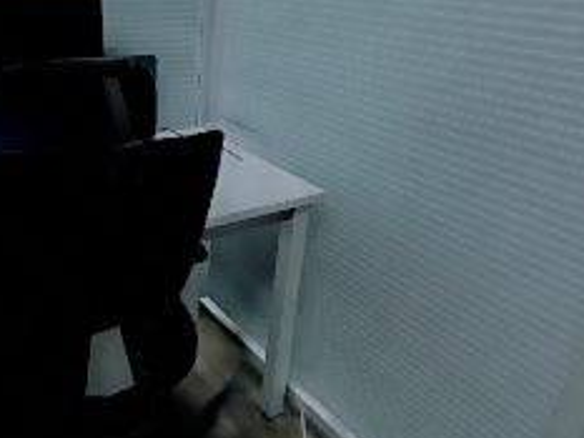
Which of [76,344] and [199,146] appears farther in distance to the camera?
[76,344]

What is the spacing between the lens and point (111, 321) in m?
0.983

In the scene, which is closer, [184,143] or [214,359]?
[184,143]

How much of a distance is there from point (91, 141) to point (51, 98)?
8.9cm

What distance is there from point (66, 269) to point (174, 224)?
202 mm

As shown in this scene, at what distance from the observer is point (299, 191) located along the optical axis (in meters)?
1.390

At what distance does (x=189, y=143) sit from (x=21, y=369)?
22.64 inches

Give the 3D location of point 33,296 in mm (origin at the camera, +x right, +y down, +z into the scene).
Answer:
(-433, 131, 849)

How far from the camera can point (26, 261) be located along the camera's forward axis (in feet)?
2.601

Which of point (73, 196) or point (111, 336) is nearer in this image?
point (73, 196)

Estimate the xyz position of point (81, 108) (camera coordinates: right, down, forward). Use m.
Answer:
(-0.315, -0.165, 0.752)

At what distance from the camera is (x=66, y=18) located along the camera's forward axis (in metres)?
1.204

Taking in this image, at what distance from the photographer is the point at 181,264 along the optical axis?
1.078m

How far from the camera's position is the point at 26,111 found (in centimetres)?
72.7

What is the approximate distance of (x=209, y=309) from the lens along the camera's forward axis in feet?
6.812

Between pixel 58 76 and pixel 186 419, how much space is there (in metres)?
1.224

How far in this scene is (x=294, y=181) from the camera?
1449mm
